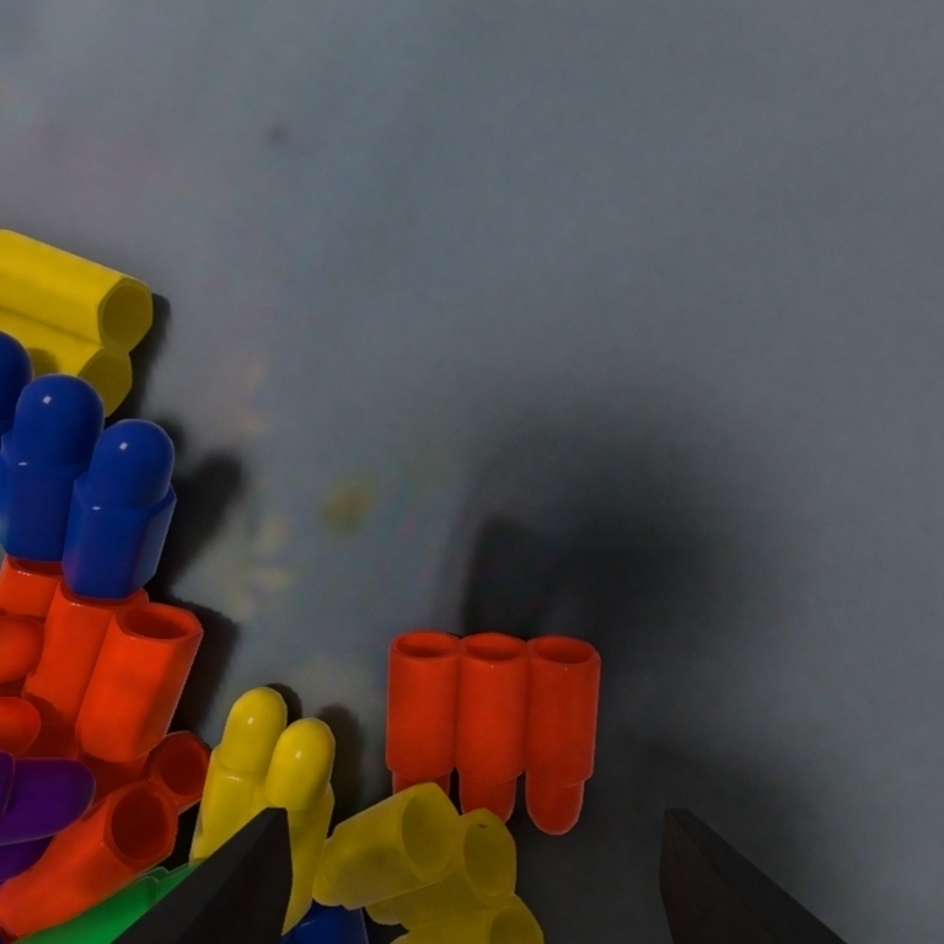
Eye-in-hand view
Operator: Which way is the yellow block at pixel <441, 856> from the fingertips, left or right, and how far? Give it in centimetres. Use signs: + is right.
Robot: -0.6
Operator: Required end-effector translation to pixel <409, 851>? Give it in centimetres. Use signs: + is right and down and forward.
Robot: (-1.3, 2.6, 2.1)
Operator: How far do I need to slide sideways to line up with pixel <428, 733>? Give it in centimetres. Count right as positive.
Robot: -0.9
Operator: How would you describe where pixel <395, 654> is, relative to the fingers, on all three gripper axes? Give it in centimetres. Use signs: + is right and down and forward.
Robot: (-1.6, -1.2, 2.9)
